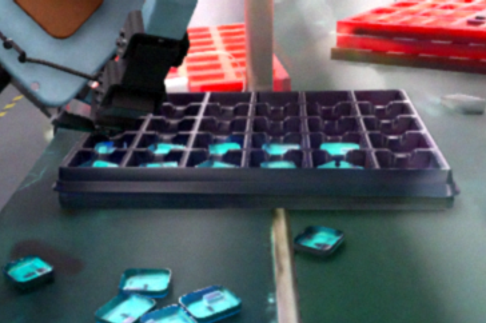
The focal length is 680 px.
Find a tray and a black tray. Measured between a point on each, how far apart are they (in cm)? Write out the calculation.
Tray: pixel (431, 60), depth ≈ 118.1 cm
Black tray: pixel (327, 115), depth ≈ 91.8 cm
Difference in the image plane ≈ 27.7 cm
Depth difference = 118.1 - 91.8 = 26.3 cm
Distance = √(difference in the image plane² + depth difference²) = √(27.7² + 26.3²) = 38.2 cm
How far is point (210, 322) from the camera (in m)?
0.544
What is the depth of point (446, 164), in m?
0.699
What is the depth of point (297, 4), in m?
1.946
